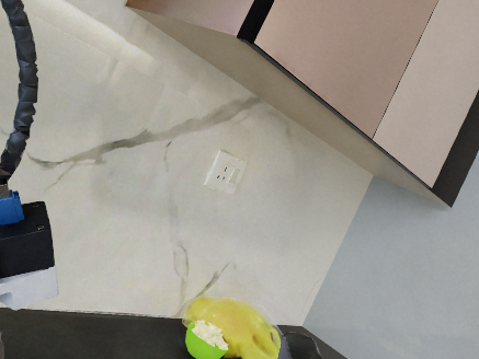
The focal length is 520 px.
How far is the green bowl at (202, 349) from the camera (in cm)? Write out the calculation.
Real size ≈ 8.1 cm
Opposite edges: (186, 334), (217, 358)
Apparent size = √((217 − 186)² + (358 − 334)²) = 39 px
Distance = focal length × real size ÷ apparent size = 520 × 8.1 ÷ 39 = 108.0 cm
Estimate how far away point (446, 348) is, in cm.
152.3
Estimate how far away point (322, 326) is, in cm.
176.1
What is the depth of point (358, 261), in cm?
175.7
